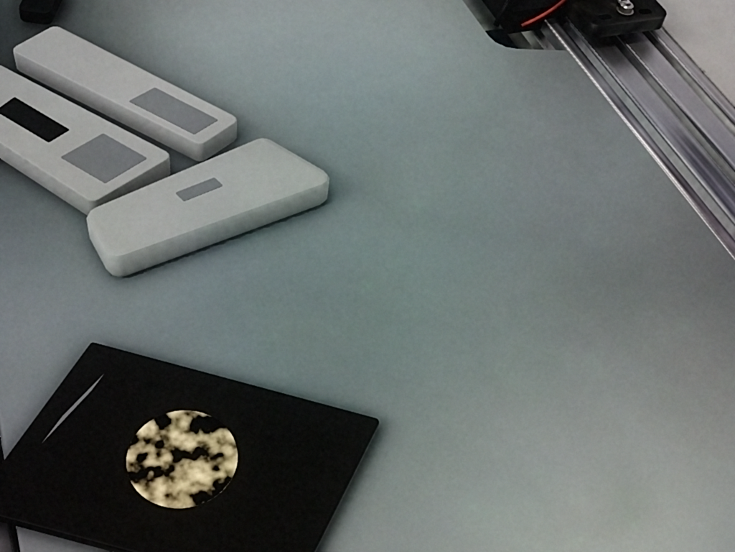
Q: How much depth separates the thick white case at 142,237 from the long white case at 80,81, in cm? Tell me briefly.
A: The gap is 8.2 cm.
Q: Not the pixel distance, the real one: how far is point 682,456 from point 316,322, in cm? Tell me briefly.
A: The distance is about 20.5 cm.
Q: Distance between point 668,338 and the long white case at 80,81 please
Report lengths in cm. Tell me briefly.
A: ~39.2 cm
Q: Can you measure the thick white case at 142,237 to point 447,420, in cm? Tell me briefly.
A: Best guess: 19.2 cm.
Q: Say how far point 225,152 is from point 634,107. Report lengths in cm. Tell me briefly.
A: I'd say 29.9 cm.
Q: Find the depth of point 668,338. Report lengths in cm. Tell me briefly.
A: Approximately 54.0 cm.
